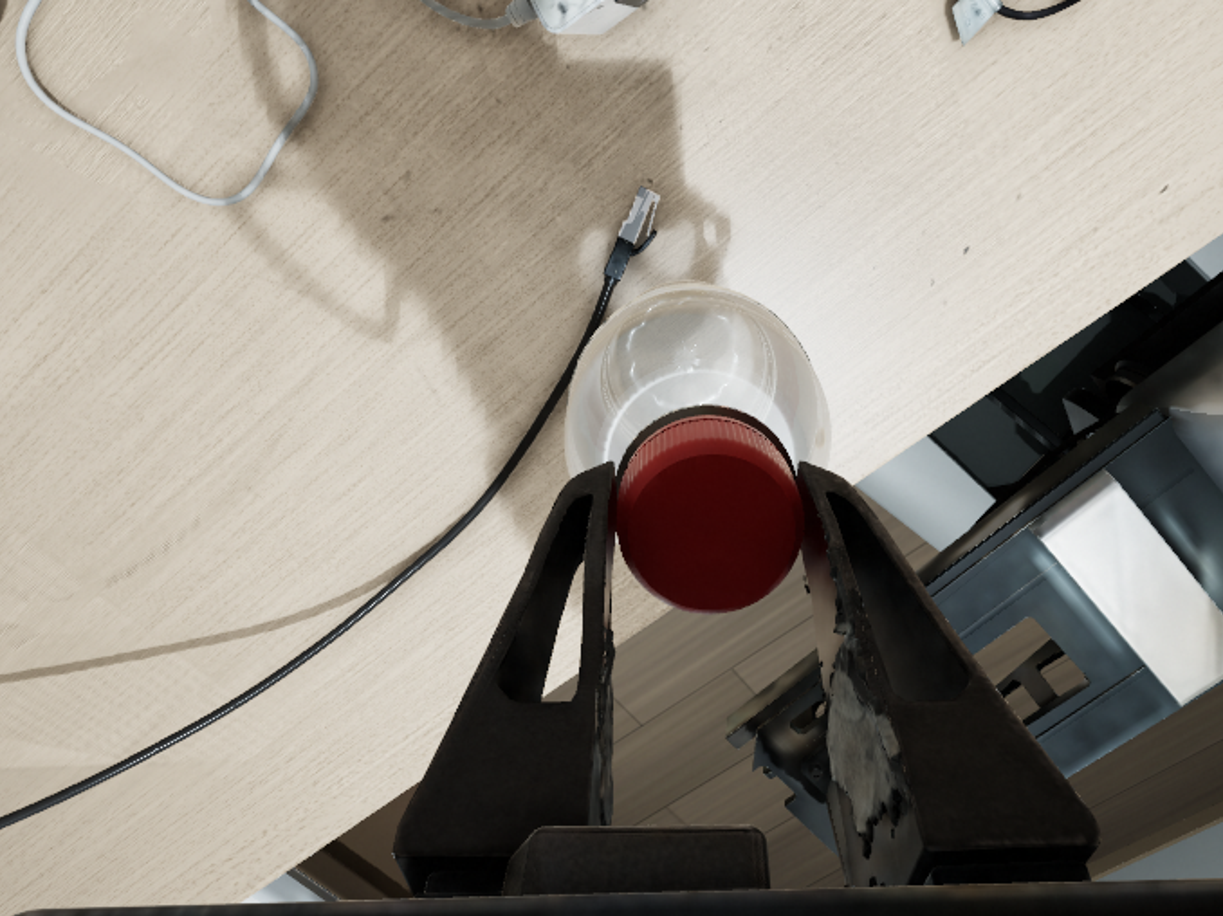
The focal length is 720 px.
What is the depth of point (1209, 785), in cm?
149.2
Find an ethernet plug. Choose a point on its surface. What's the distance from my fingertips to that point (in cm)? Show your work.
Where the fingertips would meet: pixel (707, 488), depth: about 12.1 cm
Ethernet plug: pixel (621, 247), depth: about 30.5 cm
Forward = object depth - fingertip depth = 30.5 - 12.1 = 18.4 cm
Right of the fingertips: about -2.9 cm
Down from the fingertips: about -11.1 cm
Distance = sqrt(forward^2 + right^2 + down^2) = sqrt(18.4^2 + (-2.9)^2 + (-11.1)^2) = 21.7 cm
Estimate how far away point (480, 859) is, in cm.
6.1
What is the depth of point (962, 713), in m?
0.074
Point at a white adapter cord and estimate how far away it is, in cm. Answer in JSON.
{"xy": [284, 26], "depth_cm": 27.6}
